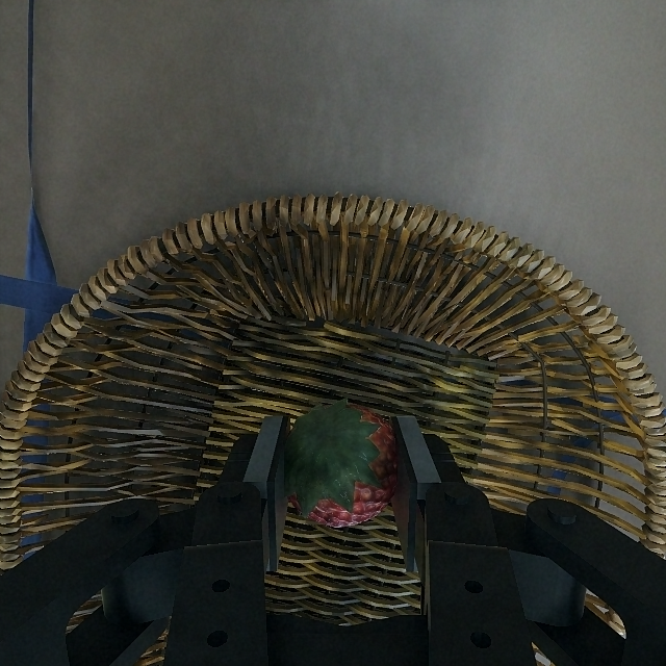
fingertip-to-brown wicker basket at (353, 306) lateral offset (mm; positive means left):
-5
the brown wicker basket at (353, 306) forward separation from fingertips along the gripper's axis (mm):
39
Gripper-view vertical move to the brown wicker basket at (353, 306):
up
